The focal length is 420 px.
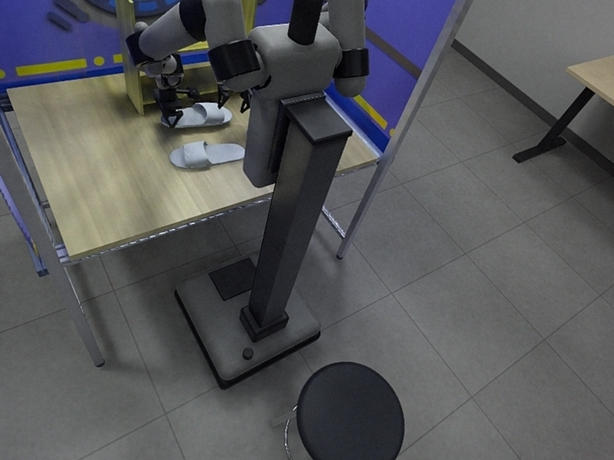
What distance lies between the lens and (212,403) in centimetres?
168.1

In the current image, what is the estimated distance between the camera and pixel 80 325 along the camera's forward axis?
1379 mm

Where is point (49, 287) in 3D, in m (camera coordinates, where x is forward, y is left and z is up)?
(1.829, 1.118, -0.249)

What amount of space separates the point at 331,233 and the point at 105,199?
132.3 centimetres

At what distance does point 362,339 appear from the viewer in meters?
1.993

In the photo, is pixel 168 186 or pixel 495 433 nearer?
pixel 168 186

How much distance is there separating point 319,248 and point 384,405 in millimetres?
1064

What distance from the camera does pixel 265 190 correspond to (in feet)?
4.663

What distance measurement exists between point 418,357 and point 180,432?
3.610 feet

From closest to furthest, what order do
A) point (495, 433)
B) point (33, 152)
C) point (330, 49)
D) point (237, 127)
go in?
point (330, 49)
point (33, 152)
point (237, 127)
point (495, 433)

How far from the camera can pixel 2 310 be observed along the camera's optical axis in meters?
1.728

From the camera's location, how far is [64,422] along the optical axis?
1534mm

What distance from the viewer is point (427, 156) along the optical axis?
116.80 inches

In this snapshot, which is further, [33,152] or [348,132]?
[33,152]

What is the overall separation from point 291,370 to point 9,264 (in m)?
1.325

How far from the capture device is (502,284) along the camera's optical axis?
2389mm

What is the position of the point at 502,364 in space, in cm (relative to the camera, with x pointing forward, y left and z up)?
(207.2, -96.3, -66.4)
